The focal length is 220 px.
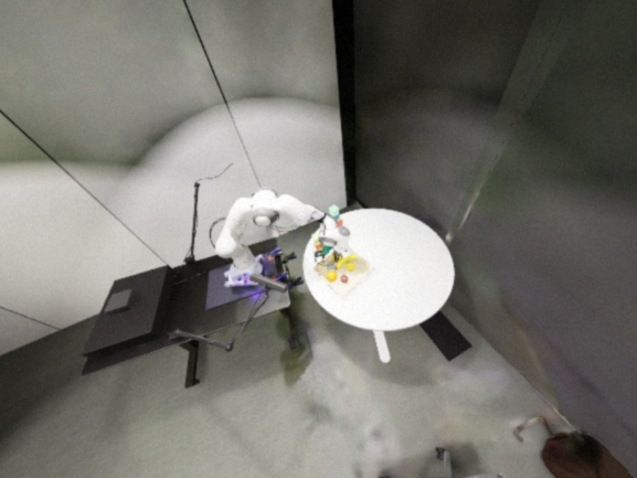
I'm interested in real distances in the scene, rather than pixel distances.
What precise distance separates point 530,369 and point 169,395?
2659 mm

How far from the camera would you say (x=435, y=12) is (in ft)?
3.596

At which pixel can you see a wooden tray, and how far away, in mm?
[368,266], 1476 mm

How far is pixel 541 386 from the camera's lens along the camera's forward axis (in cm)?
142.7

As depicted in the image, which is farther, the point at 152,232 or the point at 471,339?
the point at 152,232

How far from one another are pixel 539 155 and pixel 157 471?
2861mm

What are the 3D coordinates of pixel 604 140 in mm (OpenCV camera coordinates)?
(1009, -348, 732)

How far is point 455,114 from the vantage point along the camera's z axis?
122.1 centimetres

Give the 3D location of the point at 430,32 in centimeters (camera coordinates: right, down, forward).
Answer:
(62.1, -114.6, 116.3)

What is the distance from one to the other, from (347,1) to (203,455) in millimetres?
3414

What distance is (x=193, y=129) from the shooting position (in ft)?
5.717

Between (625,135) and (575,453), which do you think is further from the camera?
(575,453)

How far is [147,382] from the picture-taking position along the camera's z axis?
193.4cm

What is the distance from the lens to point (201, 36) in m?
1.431

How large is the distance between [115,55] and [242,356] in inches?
89.80

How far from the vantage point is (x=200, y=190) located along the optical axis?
2.067 meters

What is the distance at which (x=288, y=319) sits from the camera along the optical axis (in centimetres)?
197.9

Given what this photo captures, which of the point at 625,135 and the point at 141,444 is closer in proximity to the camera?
the point at 625,135
